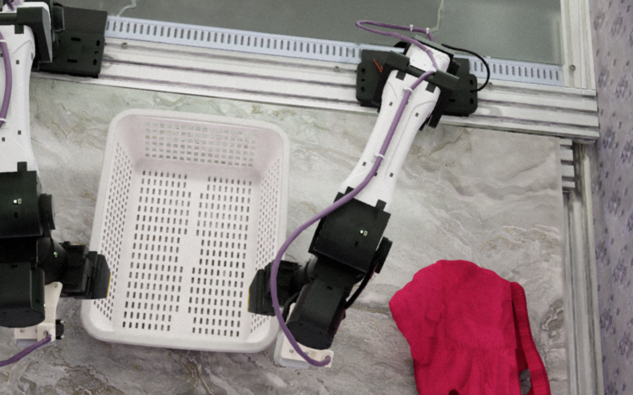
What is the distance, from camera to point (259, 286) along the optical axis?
1291 mm

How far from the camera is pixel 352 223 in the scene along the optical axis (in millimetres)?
1126

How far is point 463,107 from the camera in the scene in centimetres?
164.9

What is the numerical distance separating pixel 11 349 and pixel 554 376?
78.7 cm

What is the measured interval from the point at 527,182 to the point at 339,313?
58.8 centimetres

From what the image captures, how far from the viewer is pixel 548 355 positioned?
1.514 m

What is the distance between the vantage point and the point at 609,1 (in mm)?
1701

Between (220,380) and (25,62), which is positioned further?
(220,380)

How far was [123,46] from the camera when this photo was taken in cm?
163.2

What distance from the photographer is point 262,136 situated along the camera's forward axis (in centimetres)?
150.2

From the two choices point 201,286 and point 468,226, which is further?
point 468,226

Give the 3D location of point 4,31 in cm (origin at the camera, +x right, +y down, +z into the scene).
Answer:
(-35.4, -18.9, 114.7)

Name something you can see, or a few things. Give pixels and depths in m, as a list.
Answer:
- white plastic basket [266, 137]: 1.503 m

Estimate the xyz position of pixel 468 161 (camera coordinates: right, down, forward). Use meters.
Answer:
(0.246, -0.058, 1.634)

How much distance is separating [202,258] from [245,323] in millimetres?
119

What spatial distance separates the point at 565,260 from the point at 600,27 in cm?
42.8

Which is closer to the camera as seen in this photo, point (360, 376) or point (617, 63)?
point (360, 376)

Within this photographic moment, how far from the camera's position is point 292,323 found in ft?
3.763
